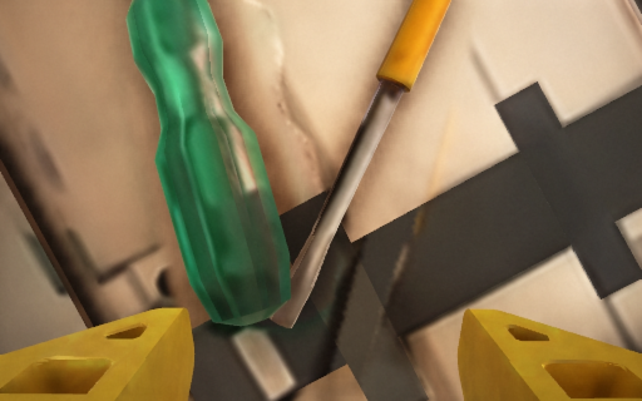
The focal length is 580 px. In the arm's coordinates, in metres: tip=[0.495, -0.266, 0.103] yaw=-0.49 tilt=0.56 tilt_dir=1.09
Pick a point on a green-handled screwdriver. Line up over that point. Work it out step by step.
Green-handled screwdriver: pixel (238, 212)
Going straight down, the gripper lands at: (323, 285)
Gap right in the image ≈ -0.020 m
Gap up in the image ≈ 0.020 m
Image right, in the arm's axes = (cos(yaw), sin(yaw)) = (cos(-0.49), sin(-0.49)) = (0.882, -0.471)
Image up, in the arm's axes = (-sin(yaw), cos(yaw)) = (0.471, 0.882)
Move = gap right · image right + gap up · image up = -0.020 · (0.882, -0.471) + 0.020 · (0.471, 0.882) = (-0.008, 0.027) m
Goal = tip + move = (0.495, -0.266) + (-0.008, 0.027) = (0.487, -0.239) m
Length of the move = √((-0.008)² + 0.027²) = 0.028 m
Already lined up (within 0.02 m)? 0.028 ≥ 0.02, so no
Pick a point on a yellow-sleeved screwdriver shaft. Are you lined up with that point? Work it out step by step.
Yellow-sleeved screwdriver shaft: pixel (418, 16)
Going straight down, the gripper lands at: (323, 285)
Gap right in the image ≈ 0.024 m
Gap up in the image ≈ 0.070 m
Image right, in the arm's axes = (cos(yaw), sin(yaw)) = (cos(-0.49), sin(-0.49)) = (0.882, -0.471)
Image up, in the arm's axes = (-sin(yaw), cos(yaw)) = (0.471, 0.882)
Move = gap right · image right + gap up · image up = 0.024 · (0.882, -0.471) + 0.070 · (0.471, 0.882) = (0.054, 0.050) m
Goal = tip + move = (0.495, -0.266) + (0.054, 0.050) = (0.549, -0.216) m
Length of the move = √(0.054² + 0.050²) = 0.074 m
Lined up (within 0.02 m)? 0.074 ≥ 0.02, so no
